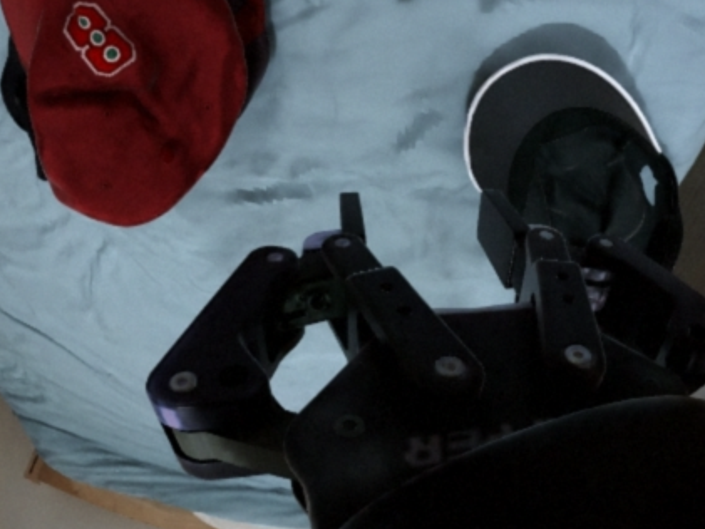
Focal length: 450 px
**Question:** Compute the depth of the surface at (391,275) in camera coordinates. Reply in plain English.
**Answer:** Its depth is about 0.101 m.

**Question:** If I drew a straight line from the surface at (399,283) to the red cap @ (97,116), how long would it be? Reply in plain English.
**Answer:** It comes to 0.233 m.

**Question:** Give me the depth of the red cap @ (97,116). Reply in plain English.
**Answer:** 0.234 m.

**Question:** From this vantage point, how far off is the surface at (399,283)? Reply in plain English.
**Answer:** 0.098 m or so.

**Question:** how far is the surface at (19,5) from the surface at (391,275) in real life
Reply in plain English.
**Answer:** Looks like 0.294 m.

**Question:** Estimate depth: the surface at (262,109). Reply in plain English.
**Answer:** Roughly 0.364 m.

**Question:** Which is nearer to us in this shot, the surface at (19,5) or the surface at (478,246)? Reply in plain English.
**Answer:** It looks like the surface at (19,5) is nearer.

